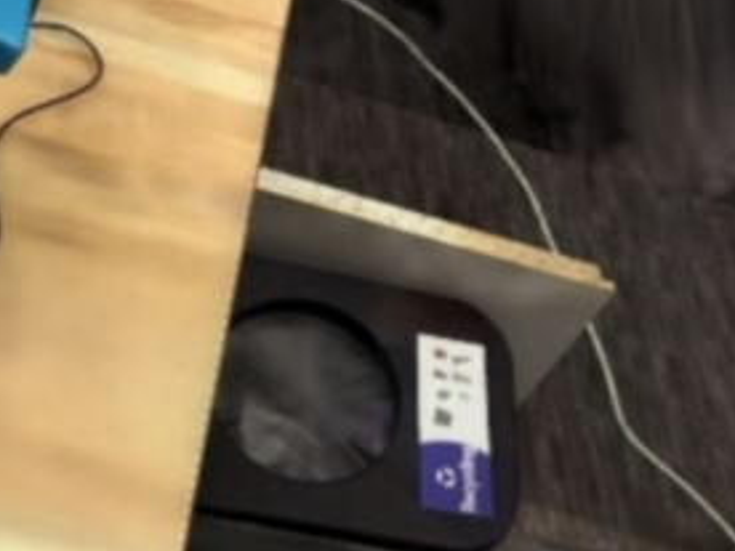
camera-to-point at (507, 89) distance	8 ft
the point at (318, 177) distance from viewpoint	7 ft
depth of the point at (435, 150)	8 ft
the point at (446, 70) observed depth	8 ft
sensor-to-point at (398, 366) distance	5 ft
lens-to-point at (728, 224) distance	8 ft
